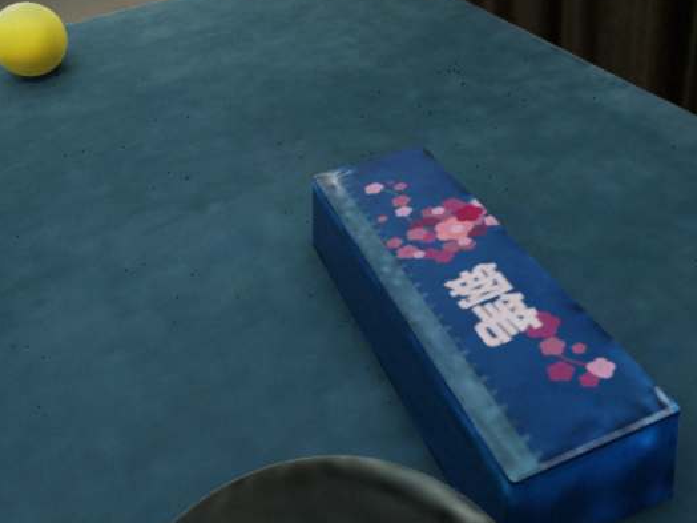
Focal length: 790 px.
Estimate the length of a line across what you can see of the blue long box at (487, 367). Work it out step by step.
Physical size ≈ 15.8 cm
Endpoints: (312, 189), (632, 514)
Size in the image = √((632 - 312)² + (514 - 189)²) = 456 px
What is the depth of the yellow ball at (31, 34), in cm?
53.0
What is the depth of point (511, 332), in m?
0.232
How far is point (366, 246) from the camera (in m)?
0.276
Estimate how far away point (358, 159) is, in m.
0.399
